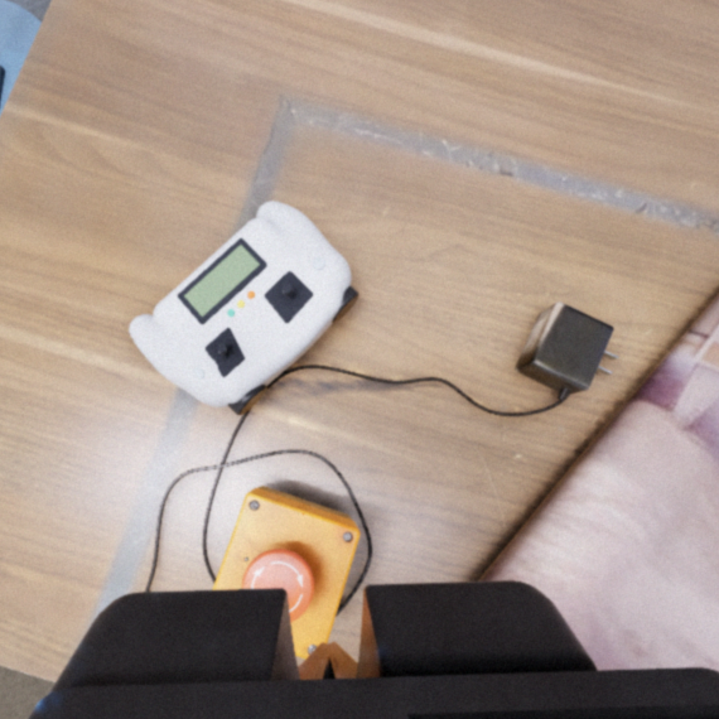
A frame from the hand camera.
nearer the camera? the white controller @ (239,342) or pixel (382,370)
The white controller @ (239,342)

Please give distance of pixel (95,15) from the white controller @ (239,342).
32.1 cm

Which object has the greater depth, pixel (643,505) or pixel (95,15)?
Pixel (95,15)

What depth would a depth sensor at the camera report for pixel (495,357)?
33.0 cm

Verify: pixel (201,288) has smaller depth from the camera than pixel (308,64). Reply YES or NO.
YES

